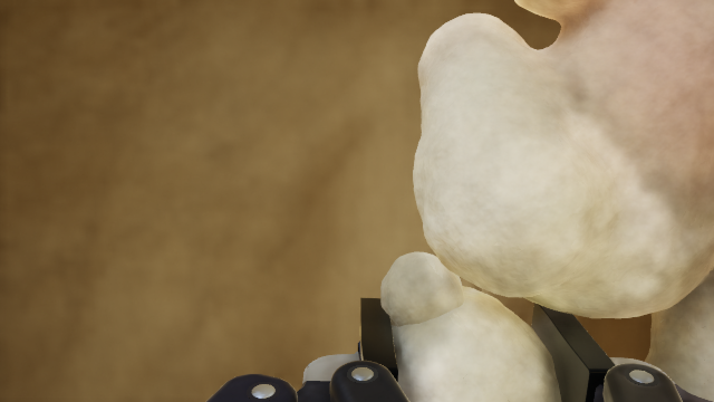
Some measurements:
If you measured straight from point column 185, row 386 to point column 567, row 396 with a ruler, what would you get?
6.0 inches
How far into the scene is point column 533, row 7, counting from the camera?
5.8 inches
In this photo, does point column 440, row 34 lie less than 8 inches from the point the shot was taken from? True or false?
true
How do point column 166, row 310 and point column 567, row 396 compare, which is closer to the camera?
point column 567, row 396
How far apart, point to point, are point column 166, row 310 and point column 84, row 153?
3.0 inches
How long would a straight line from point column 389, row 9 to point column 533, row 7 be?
4.4 inches
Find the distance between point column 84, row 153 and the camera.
10.3 inches
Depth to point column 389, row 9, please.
9.8 inches
